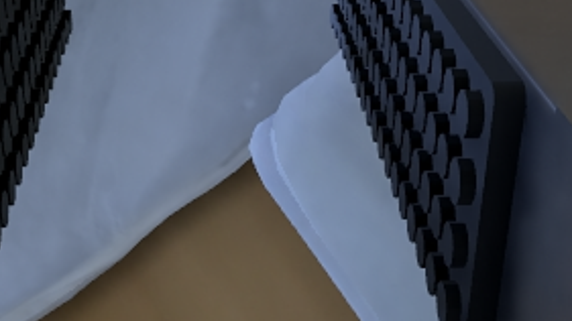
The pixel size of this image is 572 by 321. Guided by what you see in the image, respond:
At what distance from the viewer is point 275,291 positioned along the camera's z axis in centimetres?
29.0

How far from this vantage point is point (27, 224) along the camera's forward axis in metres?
0.31

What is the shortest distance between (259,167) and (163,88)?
0.240 ft

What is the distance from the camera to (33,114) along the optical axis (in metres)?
0.10

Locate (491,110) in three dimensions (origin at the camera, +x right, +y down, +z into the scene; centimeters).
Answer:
(1.2, -0.3, 6.4)

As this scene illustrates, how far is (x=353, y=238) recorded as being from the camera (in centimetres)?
19.5

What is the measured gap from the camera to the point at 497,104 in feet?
0.21

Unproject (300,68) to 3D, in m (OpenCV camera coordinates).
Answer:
(0.004, -0.024, 0.274)

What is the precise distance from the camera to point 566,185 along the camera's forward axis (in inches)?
2.23

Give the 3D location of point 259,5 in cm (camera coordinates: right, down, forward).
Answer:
(-0.7, -4.1, 27.8)

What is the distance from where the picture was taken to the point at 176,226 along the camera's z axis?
0.30 m

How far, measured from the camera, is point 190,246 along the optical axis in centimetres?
29.9

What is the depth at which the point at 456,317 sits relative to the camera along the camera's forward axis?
7.2cm
